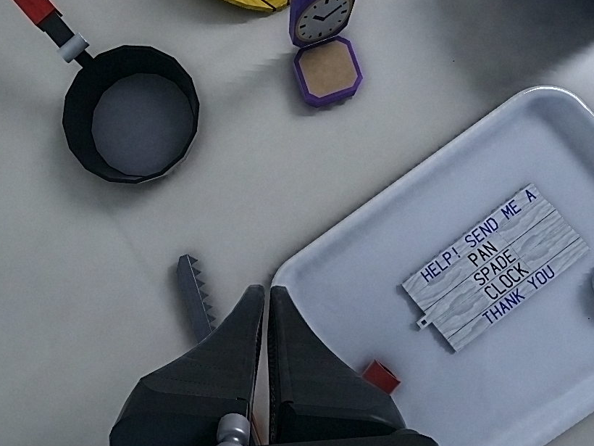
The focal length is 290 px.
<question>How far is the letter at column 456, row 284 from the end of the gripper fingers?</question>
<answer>6.3 in</answer>
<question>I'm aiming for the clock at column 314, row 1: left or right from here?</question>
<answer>Right</answer>
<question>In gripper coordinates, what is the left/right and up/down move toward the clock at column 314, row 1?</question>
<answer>Right by 1.0 in, up by 5.5 in</answer>
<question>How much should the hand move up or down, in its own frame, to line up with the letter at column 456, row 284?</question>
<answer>Down by 1.4 in</answer>
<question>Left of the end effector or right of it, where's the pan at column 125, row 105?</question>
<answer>Left</answer>
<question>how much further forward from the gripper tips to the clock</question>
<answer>4.5 in</answer>
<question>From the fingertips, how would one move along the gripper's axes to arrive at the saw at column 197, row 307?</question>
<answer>Left by 2.1 in, down by 2.2 in, forward by 2.8 in</answer>
